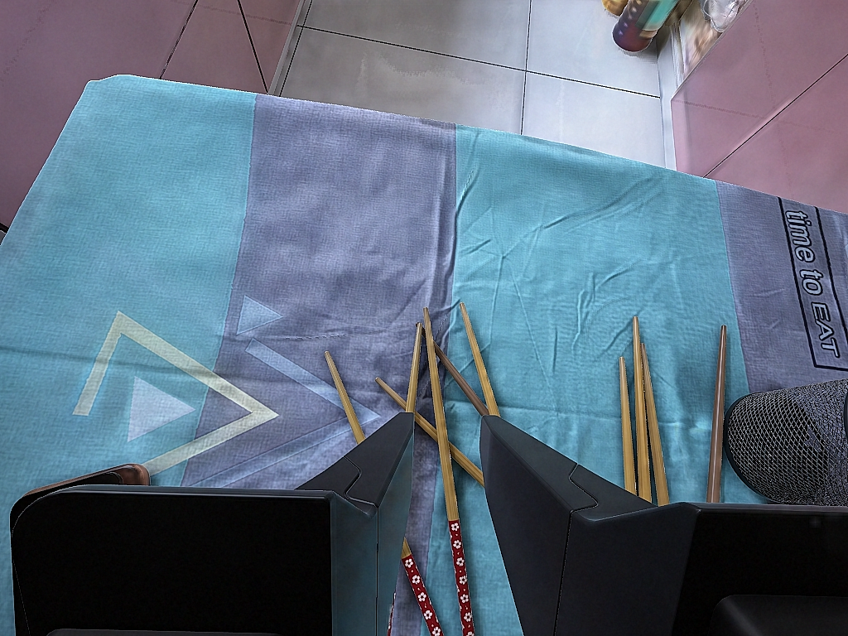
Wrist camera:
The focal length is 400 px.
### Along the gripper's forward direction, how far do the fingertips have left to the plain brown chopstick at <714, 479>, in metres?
~0.171 meters.

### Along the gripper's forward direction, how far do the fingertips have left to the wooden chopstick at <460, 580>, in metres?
~0.122 meters.

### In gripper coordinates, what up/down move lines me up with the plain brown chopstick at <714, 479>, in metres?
0.133 meters down.

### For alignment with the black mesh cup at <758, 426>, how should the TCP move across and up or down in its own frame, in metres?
0.269 meters to the right and 0.105 meters down.

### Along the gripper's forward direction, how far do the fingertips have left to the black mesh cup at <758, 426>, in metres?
~0.199 meters.

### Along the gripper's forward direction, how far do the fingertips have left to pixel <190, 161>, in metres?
~0.278 meters.

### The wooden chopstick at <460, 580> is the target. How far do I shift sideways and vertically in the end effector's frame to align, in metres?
0.019 meters to the right and 0.173 meters down.

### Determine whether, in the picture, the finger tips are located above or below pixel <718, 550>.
Above.

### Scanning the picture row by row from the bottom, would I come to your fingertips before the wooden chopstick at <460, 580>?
No.

